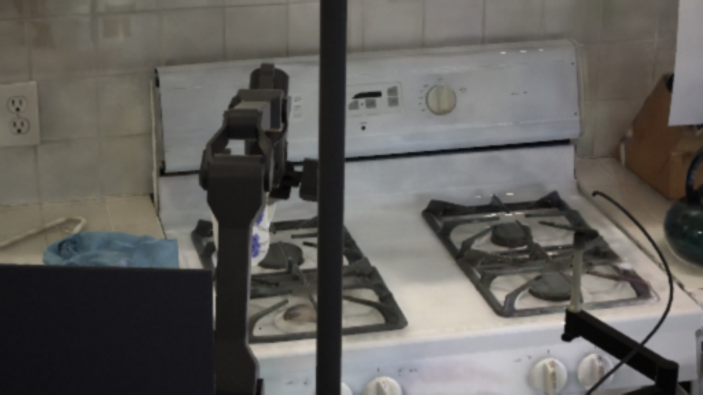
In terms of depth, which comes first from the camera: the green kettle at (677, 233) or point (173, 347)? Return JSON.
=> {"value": "point (173, 347)"}
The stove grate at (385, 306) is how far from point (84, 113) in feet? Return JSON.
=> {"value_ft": 2.3}
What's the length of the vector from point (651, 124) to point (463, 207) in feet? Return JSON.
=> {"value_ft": 1.2}
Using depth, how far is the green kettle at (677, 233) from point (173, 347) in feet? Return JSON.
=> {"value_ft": 3.8}
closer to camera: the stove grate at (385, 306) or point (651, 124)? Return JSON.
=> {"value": "stove grate at (385, 306)"}
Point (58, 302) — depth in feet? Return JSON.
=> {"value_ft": 6.0}
